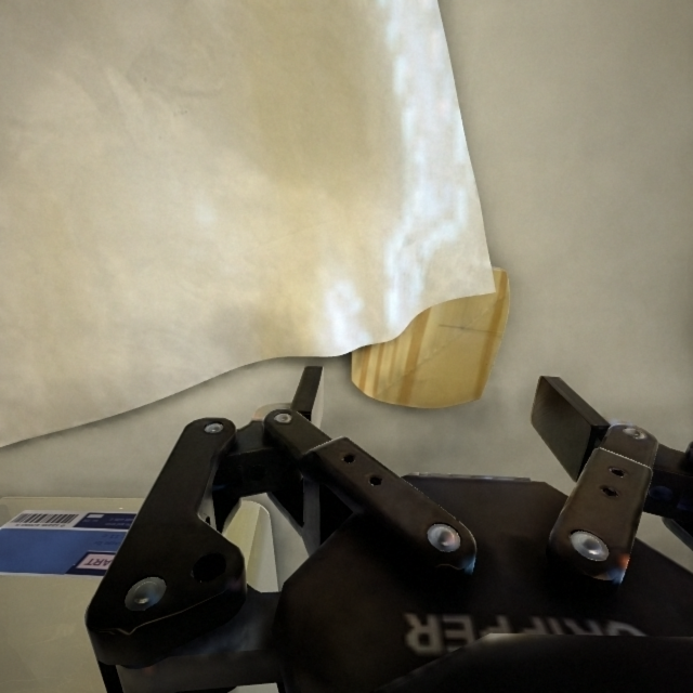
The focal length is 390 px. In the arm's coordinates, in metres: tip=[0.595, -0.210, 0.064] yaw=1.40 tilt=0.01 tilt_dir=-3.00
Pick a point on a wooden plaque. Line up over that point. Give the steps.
Wooden plaque: at (459, 349)
Spot straight below the gripper: (420, 374)
Error right in the image ≈ 0.016 m
Error up in the image ≈ 0.013 m
Image right, in the arm's axes = (cos(yaw), sin(yaw)) = (cos(1.40), sin(1.40)) = (0.170, 0.985)
Image up, in the arm's axes = (-sin(yaw), cos(yaw)) = (-0.985, 0.170)
Move = error right × image right + error up × image up = 0.016 × (0.170, 0.985) + 0.013 × (-0.985, 0.170) = (-0.010, 0.018) m
New position = tip + move = (0.595, -0.210) + (-0.010, 0.018) = (0.585, -0.192) m
Length of the move = √((-0.010)² + 0.018²) = 0.021 m
Already lined up (within 0.02 m)? 0.021 ≥ 0.02, so no
